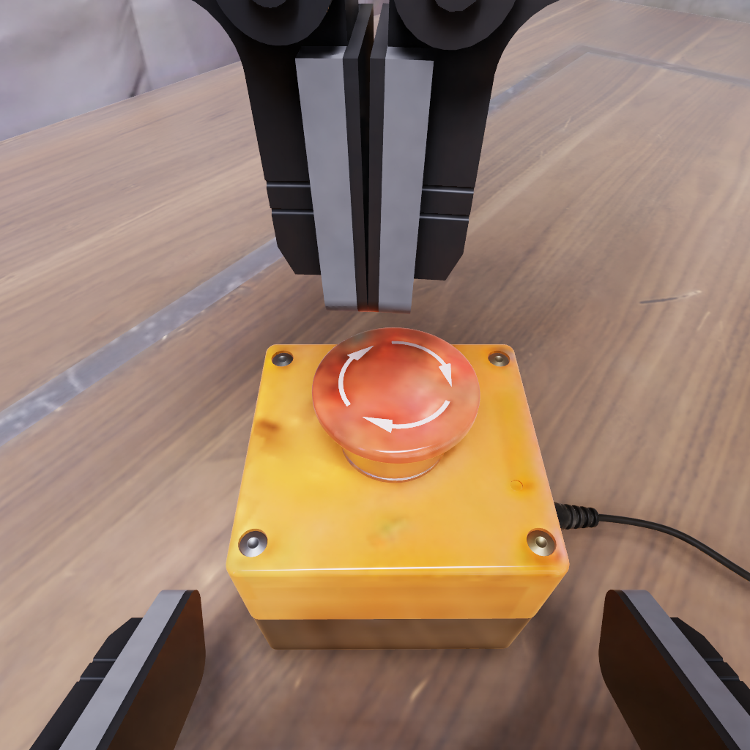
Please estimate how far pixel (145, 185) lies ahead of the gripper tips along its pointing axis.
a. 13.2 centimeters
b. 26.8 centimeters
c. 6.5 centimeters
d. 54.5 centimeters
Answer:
b
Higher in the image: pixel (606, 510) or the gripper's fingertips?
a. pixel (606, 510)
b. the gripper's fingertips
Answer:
a
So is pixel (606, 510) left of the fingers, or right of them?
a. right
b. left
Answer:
a
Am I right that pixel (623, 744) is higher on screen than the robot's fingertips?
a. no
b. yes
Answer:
a
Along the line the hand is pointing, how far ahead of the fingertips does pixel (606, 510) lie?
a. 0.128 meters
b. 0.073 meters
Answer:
b
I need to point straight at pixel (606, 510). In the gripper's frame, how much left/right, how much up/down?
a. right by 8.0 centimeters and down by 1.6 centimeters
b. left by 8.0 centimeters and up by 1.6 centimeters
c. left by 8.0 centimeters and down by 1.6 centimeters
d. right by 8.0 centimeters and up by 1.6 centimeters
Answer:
a
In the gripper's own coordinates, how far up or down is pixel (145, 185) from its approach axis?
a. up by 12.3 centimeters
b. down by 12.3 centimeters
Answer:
a
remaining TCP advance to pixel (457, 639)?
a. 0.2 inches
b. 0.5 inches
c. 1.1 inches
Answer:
c
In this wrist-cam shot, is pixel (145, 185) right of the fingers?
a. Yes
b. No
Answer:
b
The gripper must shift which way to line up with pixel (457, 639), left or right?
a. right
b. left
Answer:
a
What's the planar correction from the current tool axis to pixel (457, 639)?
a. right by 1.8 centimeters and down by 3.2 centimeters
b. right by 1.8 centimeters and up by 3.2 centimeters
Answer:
a
